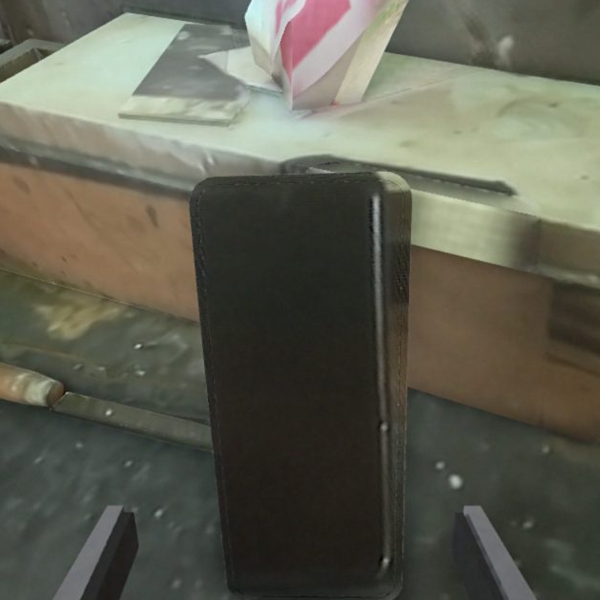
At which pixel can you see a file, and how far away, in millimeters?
(5, 385), 233 millimeters

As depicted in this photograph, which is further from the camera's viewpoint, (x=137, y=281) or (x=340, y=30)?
(x=137, y=281)

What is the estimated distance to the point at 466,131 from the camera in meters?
0.198

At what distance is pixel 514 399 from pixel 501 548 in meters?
0.147

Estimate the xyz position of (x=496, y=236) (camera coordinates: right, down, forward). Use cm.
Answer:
(7.2, -2.3, 17.0)

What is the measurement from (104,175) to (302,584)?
0.201 meters

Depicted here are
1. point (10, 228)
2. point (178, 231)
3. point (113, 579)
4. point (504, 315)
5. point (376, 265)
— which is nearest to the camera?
point (113, 579)

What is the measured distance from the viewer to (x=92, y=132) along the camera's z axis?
197mm

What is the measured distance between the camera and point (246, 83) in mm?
216

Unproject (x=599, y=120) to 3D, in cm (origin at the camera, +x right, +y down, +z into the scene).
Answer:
(13.2, -7.9, 20.8)

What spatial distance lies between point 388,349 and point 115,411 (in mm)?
151

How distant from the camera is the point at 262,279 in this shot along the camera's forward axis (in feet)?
0.551

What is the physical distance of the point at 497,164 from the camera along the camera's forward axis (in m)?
0.182

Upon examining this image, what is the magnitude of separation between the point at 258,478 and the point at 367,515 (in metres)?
0.046

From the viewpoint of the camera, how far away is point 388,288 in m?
0.167

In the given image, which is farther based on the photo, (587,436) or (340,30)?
(587,436)

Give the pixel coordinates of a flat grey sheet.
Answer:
[184, 79]

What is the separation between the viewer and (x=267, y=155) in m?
0.181

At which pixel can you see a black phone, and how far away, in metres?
(275, 273), 0.167 metres

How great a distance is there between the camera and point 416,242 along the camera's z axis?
184mm
